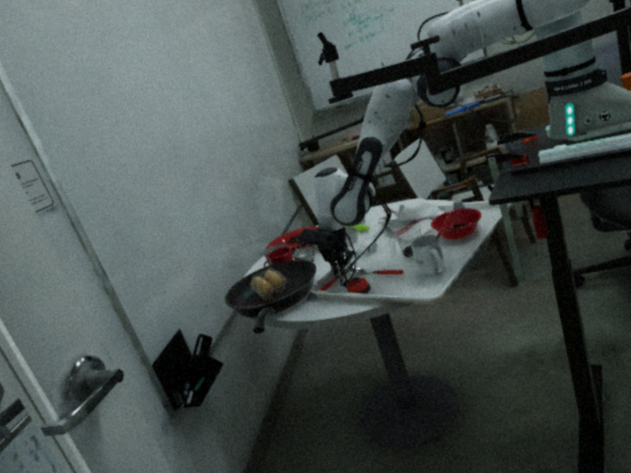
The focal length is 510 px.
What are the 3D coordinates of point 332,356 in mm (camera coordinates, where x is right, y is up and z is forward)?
(89, -608, 2598)

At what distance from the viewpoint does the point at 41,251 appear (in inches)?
35.66

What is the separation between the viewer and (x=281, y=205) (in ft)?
9.735

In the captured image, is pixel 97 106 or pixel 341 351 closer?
pixel 97 106

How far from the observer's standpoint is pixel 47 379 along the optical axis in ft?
2.862

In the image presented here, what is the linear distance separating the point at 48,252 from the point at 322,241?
29.45 inches

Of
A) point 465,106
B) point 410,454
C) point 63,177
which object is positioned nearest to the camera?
point 63,177

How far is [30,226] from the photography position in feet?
2.939

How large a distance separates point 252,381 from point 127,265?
852mm

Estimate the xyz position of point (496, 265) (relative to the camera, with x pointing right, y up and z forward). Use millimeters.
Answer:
(1043, -167, 2913)

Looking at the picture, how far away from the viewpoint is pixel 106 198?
1.487 meters

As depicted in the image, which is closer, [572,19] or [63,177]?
[572,19]

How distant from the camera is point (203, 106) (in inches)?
89.15

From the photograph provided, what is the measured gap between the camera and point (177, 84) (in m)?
2.070

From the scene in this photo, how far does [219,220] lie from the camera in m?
2.148

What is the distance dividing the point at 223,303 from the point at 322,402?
670 millimetres

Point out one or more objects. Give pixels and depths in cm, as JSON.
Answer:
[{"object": "office chair", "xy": [618, 200], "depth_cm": 210.8}, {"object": "mug", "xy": [428, 267], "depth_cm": 144.4}, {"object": "black frying pan", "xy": [291, 298], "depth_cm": 153.1}]

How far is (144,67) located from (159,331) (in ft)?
3.147
